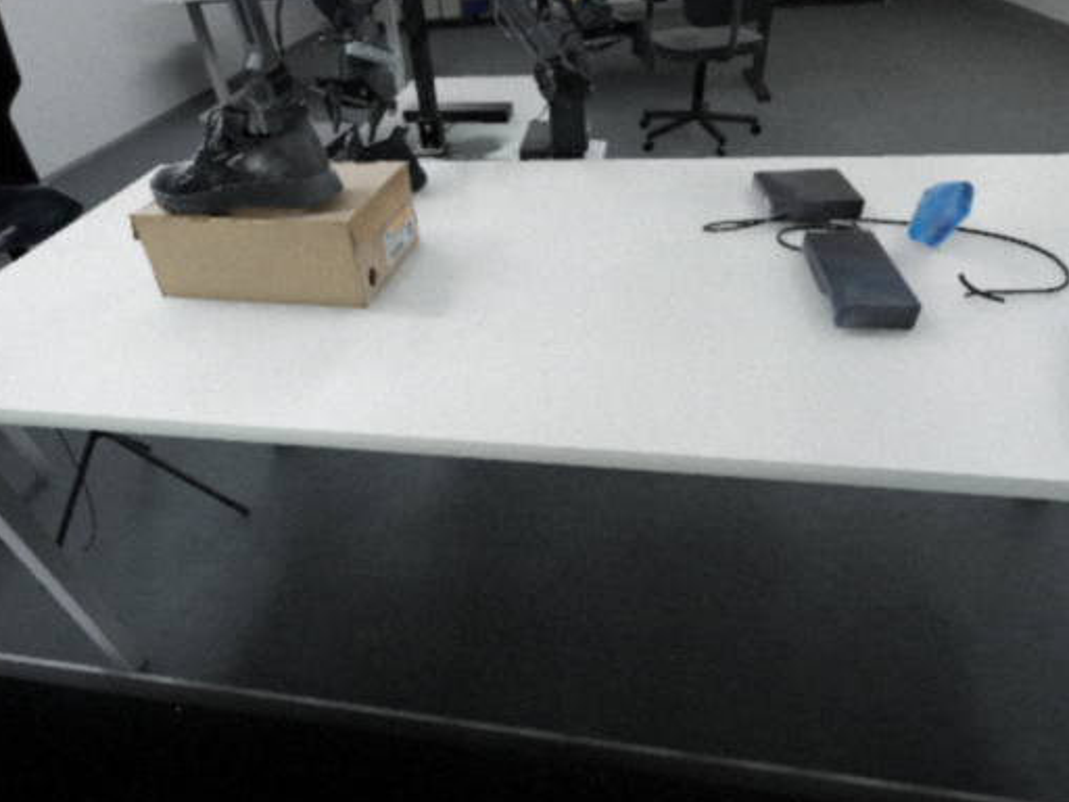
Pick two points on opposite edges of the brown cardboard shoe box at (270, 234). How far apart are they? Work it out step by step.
Real span: about 38.5 cm
Opposite edges: (134, 234), (419, 234)
Span in the image = 419 - 134 = 285 px
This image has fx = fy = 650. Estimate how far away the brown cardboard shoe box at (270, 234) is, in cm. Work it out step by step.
Distance from the camera = focal length * real span / span in the image = 650 * 38.5 / 285 = 87.8 cm
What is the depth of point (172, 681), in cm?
120.5
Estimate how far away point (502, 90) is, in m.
1.729
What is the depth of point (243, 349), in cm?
82.7
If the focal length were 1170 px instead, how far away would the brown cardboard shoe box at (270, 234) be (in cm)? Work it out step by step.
Distance from the camera = focal length * real span / span in the image = 1170 * 38.5 / 285 = 158.1 cm
